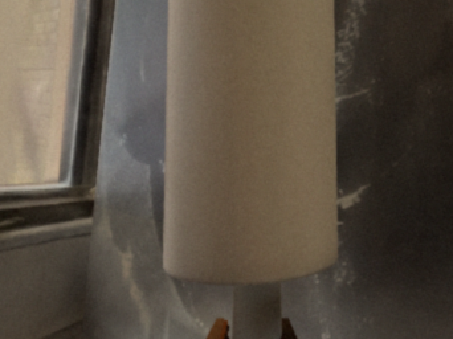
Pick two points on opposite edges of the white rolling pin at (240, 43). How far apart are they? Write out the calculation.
True size ~ 8.3 cm
Opposite edges: (167, 43), (334, 43)
Size in the image = 334 - 167 = 167 px
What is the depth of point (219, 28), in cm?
12.8
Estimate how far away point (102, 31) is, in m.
0.412
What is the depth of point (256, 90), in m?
0.127
